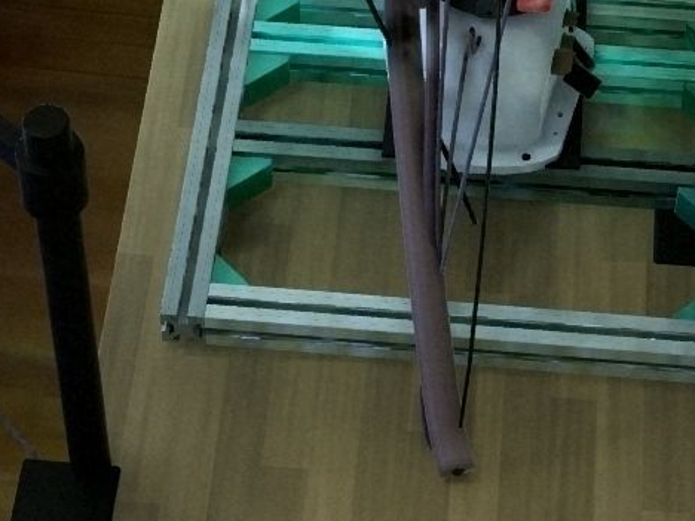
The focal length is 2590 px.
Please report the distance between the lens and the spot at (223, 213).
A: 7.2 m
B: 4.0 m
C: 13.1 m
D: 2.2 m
D
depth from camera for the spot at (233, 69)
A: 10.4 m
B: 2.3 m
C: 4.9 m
B
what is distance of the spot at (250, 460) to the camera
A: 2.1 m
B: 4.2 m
A
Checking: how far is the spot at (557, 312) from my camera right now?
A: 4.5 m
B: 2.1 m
B
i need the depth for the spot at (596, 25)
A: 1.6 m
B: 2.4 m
B
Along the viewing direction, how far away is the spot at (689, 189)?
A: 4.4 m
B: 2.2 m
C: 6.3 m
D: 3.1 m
B
